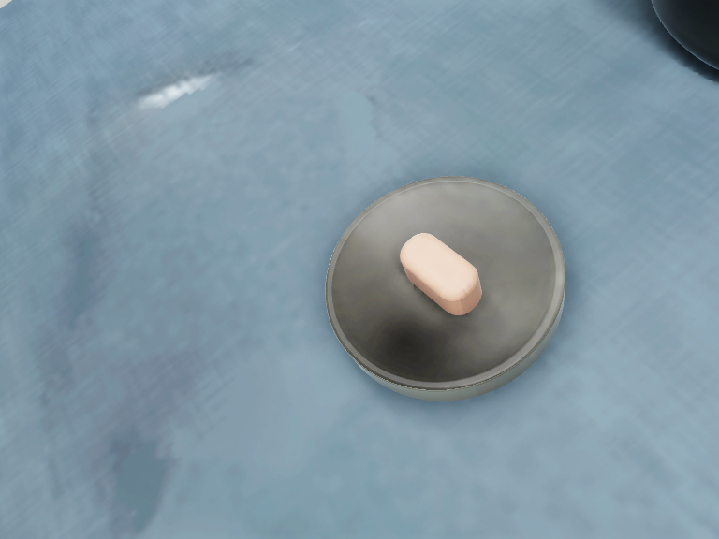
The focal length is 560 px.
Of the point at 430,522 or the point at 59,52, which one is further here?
the point at 59,52

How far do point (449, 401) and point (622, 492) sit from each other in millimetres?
38

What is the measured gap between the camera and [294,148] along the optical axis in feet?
0.589

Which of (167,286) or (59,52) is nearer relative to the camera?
(167,286)

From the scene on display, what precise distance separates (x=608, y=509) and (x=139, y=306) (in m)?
0.133

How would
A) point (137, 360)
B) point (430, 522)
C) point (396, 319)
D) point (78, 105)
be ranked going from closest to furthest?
point (430, 522)
point (396, 319)
point (137, 360)
point (78, 105)

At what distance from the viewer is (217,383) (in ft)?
0.484

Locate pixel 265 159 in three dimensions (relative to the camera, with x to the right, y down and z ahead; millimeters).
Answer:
(-30, -35, 181)

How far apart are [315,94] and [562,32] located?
0.080 metres

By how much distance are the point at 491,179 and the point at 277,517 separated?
0.101m

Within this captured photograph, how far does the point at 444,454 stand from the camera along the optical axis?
123 millimetres

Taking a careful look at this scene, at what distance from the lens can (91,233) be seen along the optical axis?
18.8 cm

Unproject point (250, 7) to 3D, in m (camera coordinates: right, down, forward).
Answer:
(-0.043, -0.104, 0.222)

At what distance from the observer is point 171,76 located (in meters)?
0.216

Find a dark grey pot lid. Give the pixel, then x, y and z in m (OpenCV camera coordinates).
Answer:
[430, 257], at (0.017, -0.003, 0.132)

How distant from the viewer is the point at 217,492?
134mm

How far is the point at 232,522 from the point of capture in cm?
12.9

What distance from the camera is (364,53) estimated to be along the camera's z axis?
191 mm
